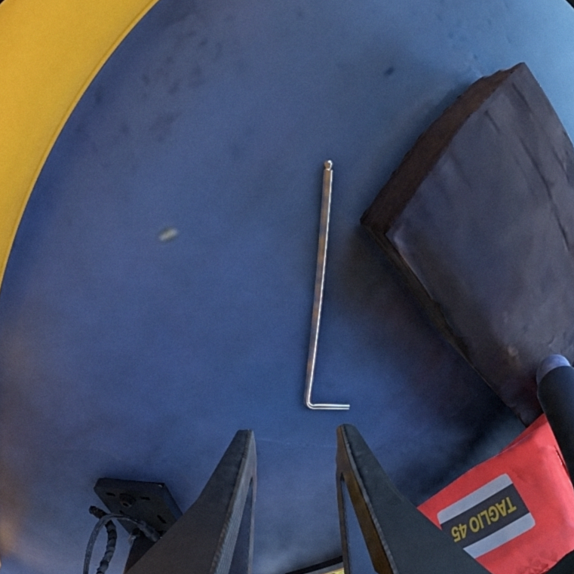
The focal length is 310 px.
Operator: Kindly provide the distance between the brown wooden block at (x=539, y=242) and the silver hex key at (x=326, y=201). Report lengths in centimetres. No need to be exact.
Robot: 11 centimetres
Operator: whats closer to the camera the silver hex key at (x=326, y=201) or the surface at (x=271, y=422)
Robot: The silver hex key at (x=326, y=201)
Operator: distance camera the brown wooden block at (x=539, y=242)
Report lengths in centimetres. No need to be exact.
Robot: 11 centimetres
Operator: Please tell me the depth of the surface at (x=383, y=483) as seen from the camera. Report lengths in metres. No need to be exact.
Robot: 0.06 metres
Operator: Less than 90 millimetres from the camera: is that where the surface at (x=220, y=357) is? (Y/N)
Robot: N
